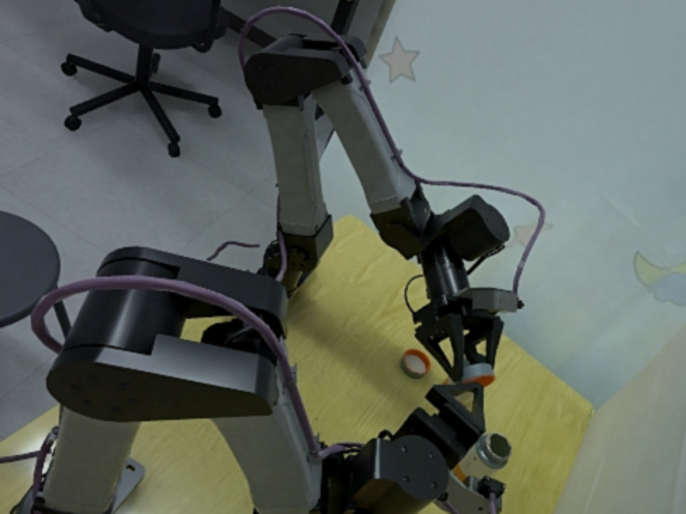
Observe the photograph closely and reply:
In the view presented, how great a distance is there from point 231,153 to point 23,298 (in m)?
1.391

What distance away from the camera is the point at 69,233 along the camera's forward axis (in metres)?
1.831

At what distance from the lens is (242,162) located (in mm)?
2382

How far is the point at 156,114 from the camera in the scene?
7.345ft

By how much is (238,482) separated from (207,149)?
6.039 ft

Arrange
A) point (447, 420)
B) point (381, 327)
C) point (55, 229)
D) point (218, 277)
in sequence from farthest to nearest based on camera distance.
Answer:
point (55, 229) > point (381, 327) > point (447, 420) > point (218, 277)

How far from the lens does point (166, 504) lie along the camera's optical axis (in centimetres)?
67.5

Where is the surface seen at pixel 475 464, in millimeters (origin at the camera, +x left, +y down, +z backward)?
(-186, 290, -788)

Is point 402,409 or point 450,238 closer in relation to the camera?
point 450,238

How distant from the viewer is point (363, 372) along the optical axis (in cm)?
90.6

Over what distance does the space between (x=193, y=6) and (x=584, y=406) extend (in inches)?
74.91

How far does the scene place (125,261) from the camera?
1.186ft

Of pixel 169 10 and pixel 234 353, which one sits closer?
pixel 234 353

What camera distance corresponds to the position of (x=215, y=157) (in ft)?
7.681

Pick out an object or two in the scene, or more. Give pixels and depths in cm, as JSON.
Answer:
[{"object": "vitamin jar lid", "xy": [419, 361], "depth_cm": 95.7}]

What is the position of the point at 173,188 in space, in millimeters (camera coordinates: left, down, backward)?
(625, -252, -2133)

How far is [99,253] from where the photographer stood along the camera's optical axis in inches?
71.56

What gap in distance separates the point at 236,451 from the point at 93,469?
123 mm
